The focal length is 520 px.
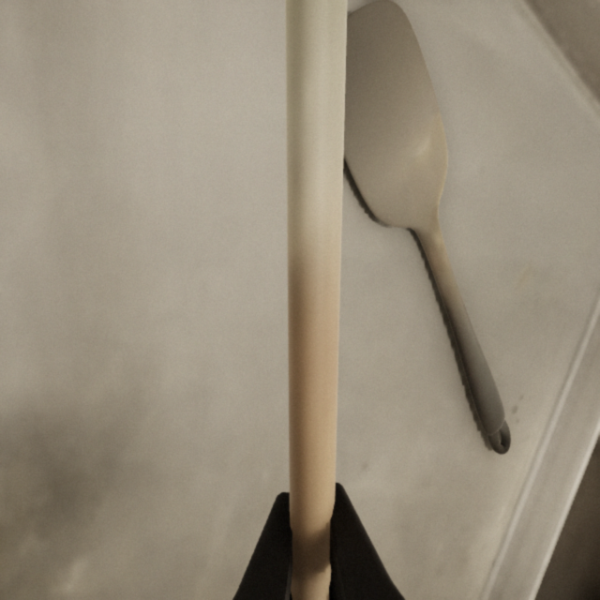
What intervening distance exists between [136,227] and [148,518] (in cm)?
10.9

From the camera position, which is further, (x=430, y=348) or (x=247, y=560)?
(x=430, y=348)

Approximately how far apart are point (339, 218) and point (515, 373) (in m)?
0.288

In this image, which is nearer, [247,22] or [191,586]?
[247,22]

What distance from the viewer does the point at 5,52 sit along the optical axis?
134mm

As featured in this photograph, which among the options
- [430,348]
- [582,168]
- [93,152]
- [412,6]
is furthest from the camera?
[582,168]

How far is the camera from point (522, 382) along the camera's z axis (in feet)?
1.111

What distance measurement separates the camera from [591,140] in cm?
31.7

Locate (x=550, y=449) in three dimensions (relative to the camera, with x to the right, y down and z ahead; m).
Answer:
(0.183, 0.109, 0.377)

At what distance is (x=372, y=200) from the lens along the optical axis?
8.42 inches

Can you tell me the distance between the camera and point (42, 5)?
0.136 meters

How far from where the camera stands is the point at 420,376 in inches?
10.70

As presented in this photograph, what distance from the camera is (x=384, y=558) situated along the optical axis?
11.51 inches

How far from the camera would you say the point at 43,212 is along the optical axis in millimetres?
148

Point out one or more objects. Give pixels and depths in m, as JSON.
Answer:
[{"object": "grey long-handled spatula", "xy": [392, 142], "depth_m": 0.211}]

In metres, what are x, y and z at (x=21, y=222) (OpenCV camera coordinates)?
(-0.078, -0.022, 0.145)

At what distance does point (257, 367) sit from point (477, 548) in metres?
0.251

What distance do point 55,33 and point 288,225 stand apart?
0.347 ft
